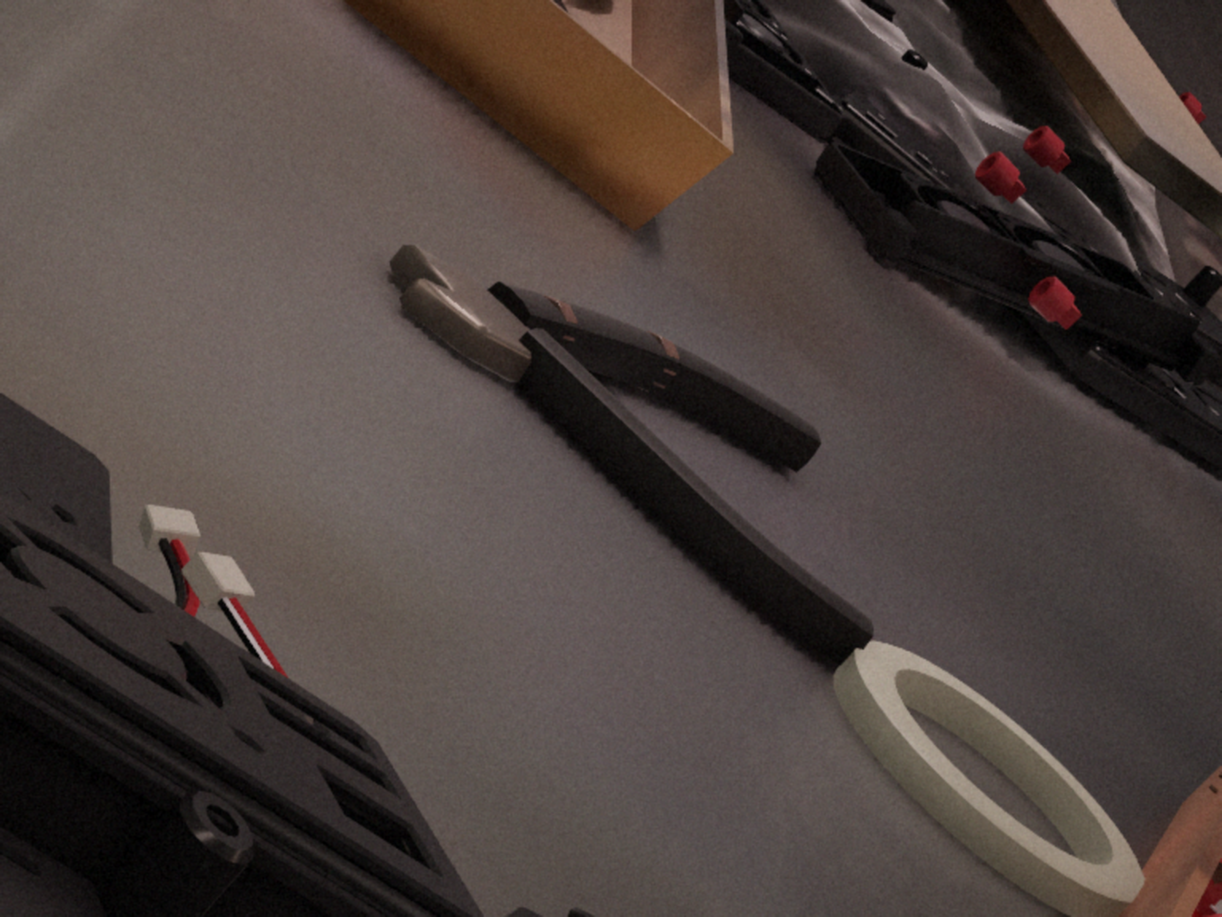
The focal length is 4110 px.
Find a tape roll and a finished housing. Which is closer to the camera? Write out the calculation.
Tape roll: pixel (1113, 877), depth ≈ 85.3 cm
Finished housing: pixel (936, 233), depth ≈ 131.7 cm
Compare the depths: 85.3 < 131.7
Closer to the camera: tape roll
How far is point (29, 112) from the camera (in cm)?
80.2
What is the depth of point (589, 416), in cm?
87.3
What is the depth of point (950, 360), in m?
1.251
